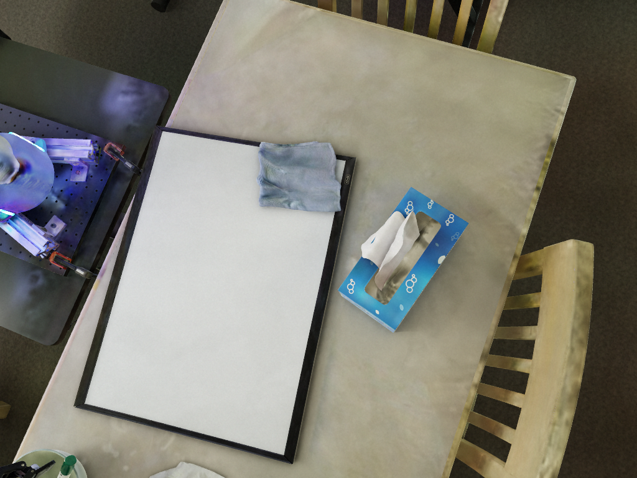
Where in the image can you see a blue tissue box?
(437, 241)

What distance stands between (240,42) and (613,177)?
131.1 cm

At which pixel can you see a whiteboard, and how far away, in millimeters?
(183,346), 987 millimeters

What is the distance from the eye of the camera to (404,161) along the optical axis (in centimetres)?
102.9

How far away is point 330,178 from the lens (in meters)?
1.007

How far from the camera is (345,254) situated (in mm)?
1002

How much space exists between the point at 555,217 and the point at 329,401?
1145mm

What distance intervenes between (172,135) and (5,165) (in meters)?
0.311

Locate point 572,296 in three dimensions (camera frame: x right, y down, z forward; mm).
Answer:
(399, 90, 815)

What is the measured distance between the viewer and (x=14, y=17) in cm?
215.2

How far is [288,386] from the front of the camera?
0.948m

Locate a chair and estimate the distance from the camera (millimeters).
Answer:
(542, 407), 813 millimeters

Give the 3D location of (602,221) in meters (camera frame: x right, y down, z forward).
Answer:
(0.929, -0.058, 1.696)

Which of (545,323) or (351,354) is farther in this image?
(351,354)

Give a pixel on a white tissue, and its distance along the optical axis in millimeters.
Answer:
[381,254], 892 millimeters

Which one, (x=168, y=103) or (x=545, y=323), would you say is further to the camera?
(x=168, y=103)

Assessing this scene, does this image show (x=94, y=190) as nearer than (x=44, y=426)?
No

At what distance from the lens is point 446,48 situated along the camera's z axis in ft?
3.510

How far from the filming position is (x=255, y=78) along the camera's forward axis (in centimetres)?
110.8

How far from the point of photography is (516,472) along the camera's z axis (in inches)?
32.26

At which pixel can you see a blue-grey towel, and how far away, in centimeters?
(290,172), 101.5 centimeters

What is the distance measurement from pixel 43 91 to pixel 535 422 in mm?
1220
